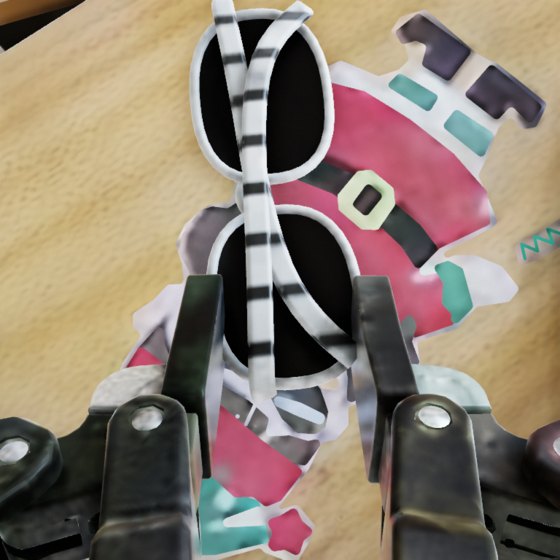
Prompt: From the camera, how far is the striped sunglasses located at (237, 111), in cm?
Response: 14.4

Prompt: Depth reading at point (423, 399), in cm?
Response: 10.0

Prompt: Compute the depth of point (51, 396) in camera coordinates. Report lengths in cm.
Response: 17.8

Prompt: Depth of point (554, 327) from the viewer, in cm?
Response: 18.0

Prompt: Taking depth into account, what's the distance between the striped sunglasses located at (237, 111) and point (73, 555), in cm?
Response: 9.3

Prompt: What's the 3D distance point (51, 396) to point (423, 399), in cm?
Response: 11.5

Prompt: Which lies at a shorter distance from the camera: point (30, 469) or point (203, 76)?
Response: point (30, 469)

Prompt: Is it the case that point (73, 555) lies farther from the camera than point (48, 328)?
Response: No

